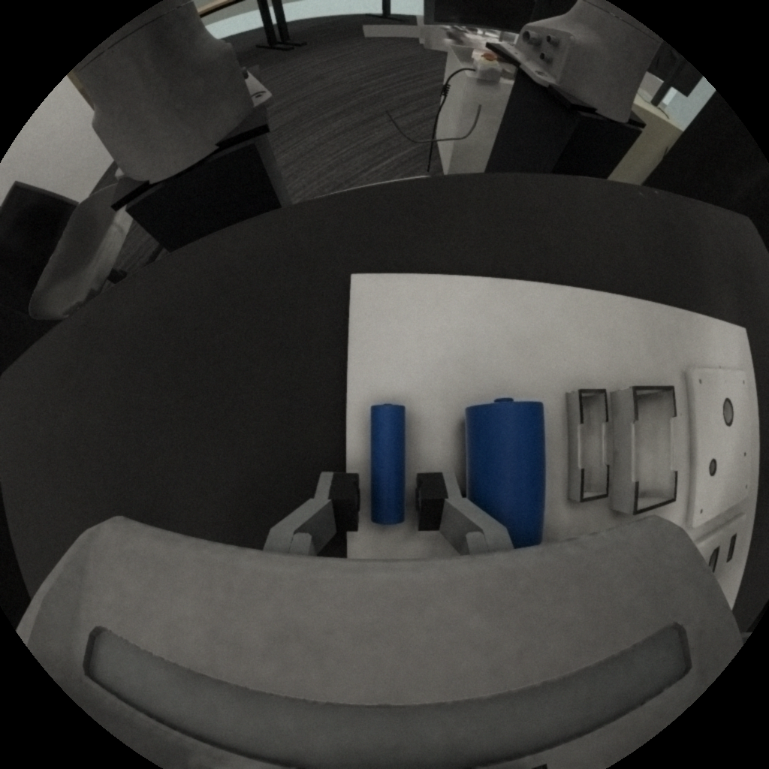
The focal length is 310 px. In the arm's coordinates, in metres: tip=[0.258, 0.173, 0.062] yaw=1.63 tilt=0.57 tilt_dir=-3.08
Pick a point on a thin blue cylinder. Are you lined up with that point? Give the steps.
Thin blue cylinder: pixel (393, 417)
Going straight down, the gripper lands at: (387, 478)
Error right in the image ≈ 0.003 m
Error up in the image ≈ 0.027 m
Image right, in the arm's axes = (cos(yaw), sin(yaw)) = (cos(1.63), sin(1.63)) = (-0.059, 0.998)
Image up, in the arm's axes = (-sin(yaw), cos(yaw)) = (-0.998, -0.059)
Move = error right · image right + error up · image up = 0.003 · (-0.059, 0.998) + 0.027 · (-0.998, -0.059) = (-0.027, 0.001) m
Goal = tip + move = (0.258, 0.173) + (-0.027, 0.001) = (0.231, 0.174) m
Distance to move = √((-0.027)² + 0.001²) = 0.027 m
Lined up (within 0.02 m)? 0.027 ≥ 0.02, so no
